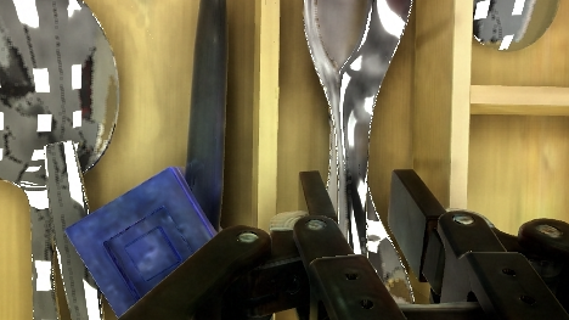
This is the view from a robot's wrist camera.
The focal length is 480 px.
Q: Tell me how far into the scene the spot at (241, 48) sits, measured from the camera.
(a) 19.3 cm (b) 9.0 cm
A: (a)
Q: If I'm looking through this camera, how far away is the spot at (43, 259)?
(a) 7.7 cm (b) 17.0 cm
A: (b)
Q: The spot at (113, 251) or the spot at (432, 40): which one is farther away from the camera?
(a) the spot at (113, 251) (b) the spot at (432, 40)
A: (b)
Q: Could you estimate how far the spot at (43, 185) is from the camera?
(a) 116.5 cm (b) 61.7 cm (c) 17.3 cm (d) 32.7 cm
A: (c)
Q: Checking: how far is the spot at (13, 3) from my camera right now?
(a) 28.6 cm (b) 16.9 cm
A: (b)
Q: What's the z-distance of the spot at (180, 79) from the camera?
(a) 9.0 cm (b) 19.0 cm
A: (b)
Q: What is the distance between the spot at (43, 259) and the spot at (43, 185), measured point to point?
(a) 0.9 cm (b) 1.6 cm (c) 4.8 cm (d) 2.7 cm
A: (d)
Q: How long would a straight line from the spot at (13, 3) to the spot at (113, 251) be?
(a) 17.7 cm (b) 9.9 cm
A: (b)
